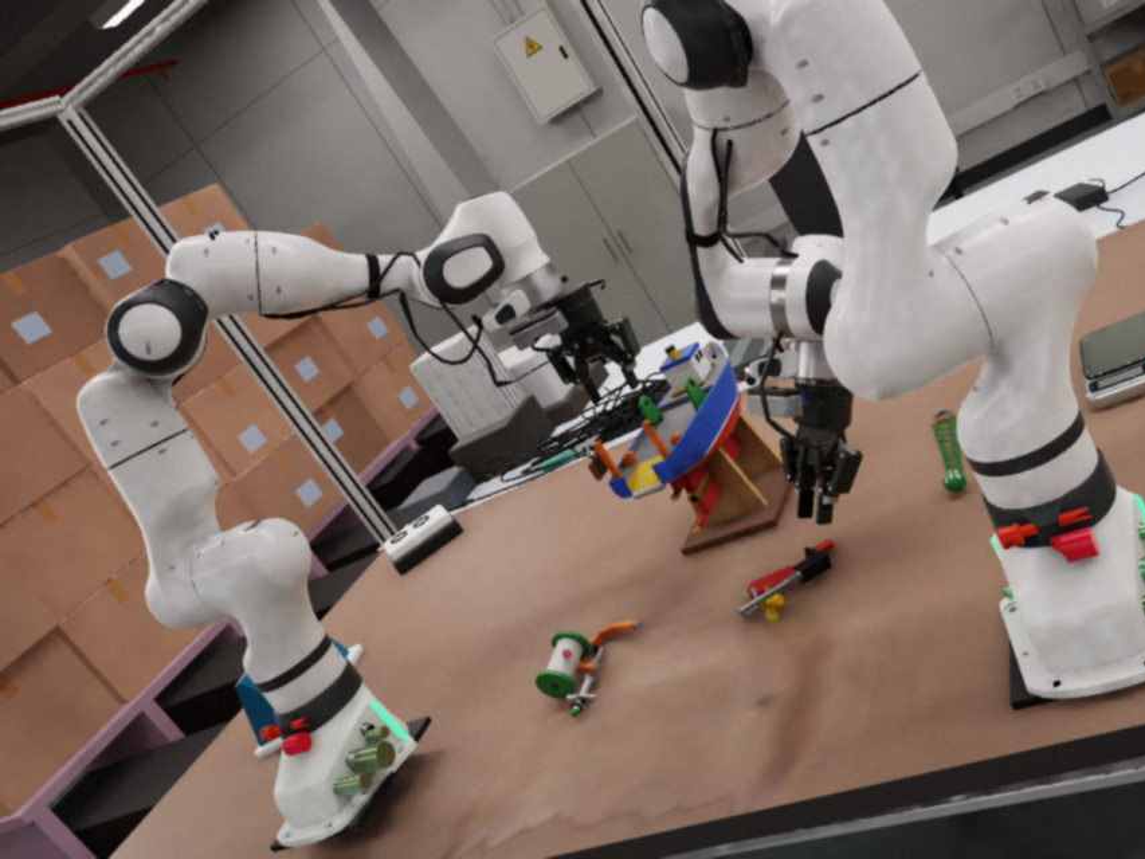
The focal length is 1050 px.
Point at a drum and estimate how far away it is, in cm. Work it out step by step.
Location: (571, 651)
Endpoints: (551, 696), (575, 632)
Span in the image = sqrt((575 - 551)^2 + (696 - 632)^2) = 68 px
Real span ≈ 9.2 cm
Distance = focal length * real span / span in the image = 1050 * 9.2 / 68 = 142.1 cm
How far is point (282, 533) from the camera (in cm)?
134.2
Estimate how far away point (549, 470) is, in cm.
244.9
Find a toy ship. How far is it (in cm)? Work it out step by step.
Location: (728, 483)
Endpoints: (659, 402), (732, 540)
Span in the image = sqrt((732 - 659)^2 + (540 - 402)^2) = 156 px
Real span ≈ 24.7 cm
Distance = focal length * real span / span in the image = 1050 * 24.7 / 156 = 166.2 cm
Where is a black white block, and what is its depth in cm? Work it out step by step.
Location: (411, 553)
Endpoints: (390, 560), (452, 516)
Span in the image = sqrt((452 - 390)^2 + (560 - 516)^2) = 76 px
Real span ≈ 16.5 cm
Distance = focal length * real span / span in the image = 1050 * 16.5 / 76 = 228.0 cm
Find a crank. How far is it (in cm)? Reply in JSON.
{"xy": [814, 559], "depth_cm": 135.4}
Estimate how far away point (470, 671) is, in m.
1.69
